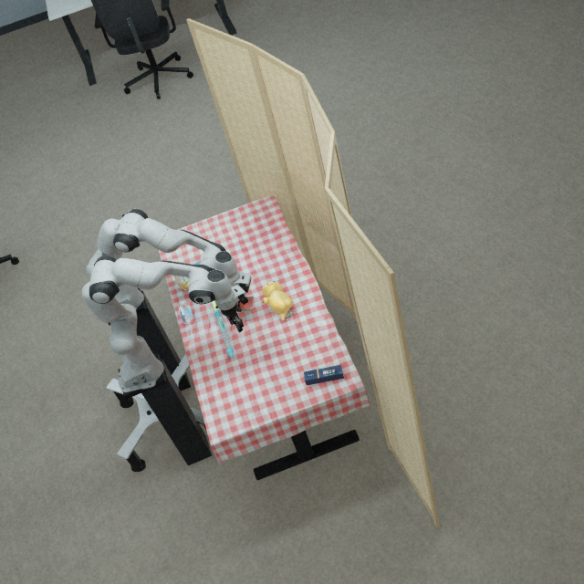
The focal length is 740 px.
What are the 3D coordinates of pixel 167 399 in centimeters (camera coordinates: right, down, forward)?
(-60.4, 52.0, 361.0)

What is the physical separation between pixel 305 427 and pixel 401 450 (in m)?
0.526

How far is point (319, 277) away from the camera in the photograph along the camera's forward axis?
457.9 cm

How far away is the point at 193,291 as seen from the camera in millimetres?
3066

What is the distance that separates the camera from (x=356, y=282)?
2.880 metres

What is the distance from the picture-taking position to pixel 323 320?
11.648ft

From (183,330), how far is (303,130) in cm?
113.6

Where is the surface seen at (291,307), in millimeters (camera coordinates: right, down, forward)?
(-2, 78, 3645)

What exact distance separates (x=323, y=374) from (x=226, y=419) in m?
0.472

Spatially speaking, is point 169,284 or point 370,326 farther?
point 169,284

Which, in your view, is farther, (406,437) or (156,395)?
(156,395)

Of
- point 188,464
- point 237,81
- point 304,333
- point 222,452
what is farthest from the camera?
point 188,464

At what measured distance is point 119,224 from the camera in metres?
3.379

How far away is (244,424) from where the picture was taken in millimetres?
3257

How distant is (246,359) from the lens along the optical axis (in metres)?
3.491

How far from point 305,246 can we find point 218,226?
58.1cm

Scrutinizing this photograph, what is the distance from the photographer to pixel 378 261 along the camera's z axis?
2.408 m
